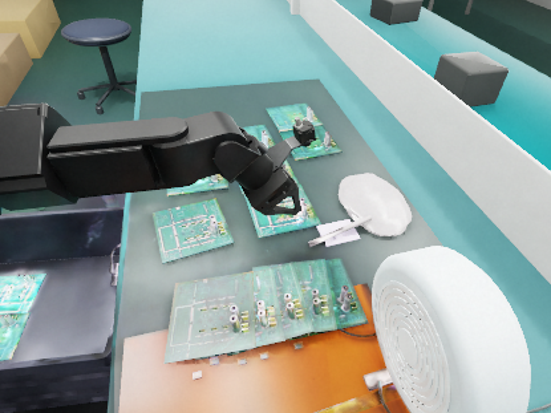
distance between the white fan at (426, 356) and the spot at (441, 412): 2 inches.
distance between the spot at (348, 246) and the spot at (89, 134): 17 inches.
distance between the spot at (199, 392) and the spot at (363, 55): 41 inches.
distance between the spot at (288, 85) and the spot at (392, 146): 16 inches.
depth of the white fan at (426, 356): 14 inches.
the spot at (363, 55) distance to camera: 45 inches.
